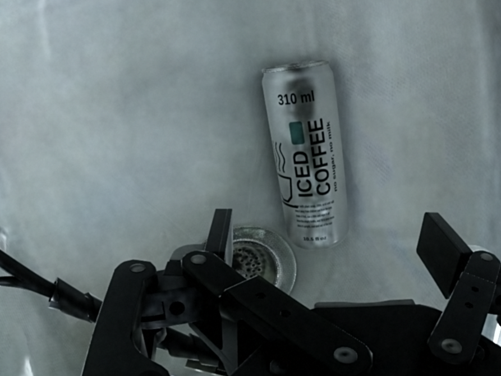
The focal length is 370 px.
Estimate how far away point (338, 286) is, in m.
0.39
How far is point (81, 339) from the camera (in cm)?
33.9
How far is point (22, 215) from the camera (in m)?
0.28
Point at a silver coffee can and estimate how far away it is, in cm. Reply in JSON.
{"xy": [304, 110], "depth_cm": 26.4}
